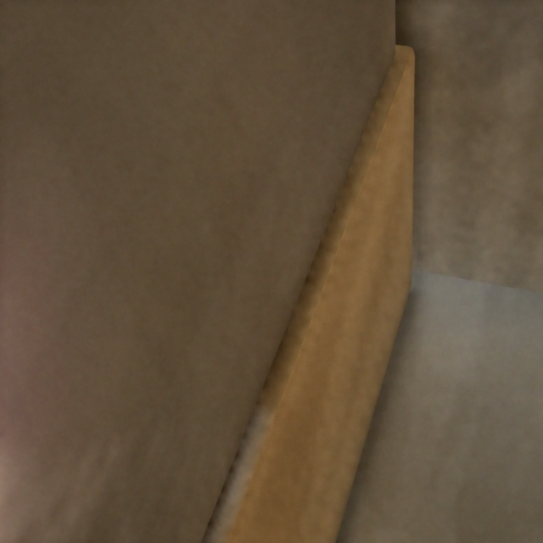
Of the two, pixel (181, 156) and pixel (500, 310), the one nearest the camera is pixel (181, 156).
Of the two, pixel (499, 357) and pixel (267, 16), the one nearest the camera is pixel (267, 16).
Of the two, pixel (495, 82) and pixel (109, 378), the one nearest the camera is pixel (109, 378).
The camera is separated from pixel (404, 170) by 304 millimetres.
